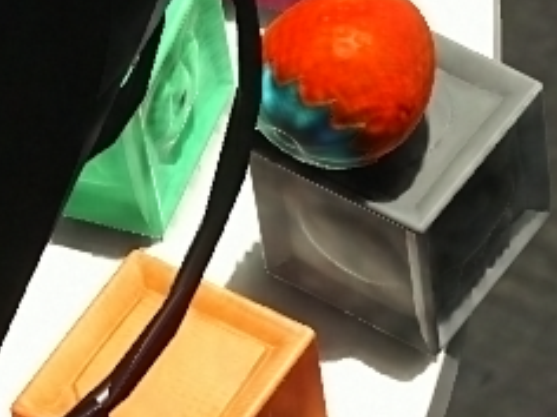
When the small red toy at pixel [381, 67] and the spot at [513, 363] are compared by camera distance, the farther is the spot at [513, 363].
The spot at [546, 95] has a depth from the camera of 217.1 cm.
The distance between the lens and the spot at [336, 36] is 111.8 cm.
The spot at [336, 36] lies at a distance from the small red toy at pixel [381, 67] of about 1.3 cm.
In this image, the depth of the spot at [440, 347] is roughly 117.3 cm.
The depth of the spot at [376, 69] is 111.7 cm.
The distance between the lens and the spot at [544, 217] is 119.5 cm.
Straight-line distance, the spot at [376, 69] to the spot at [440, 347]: 9.0 cm.
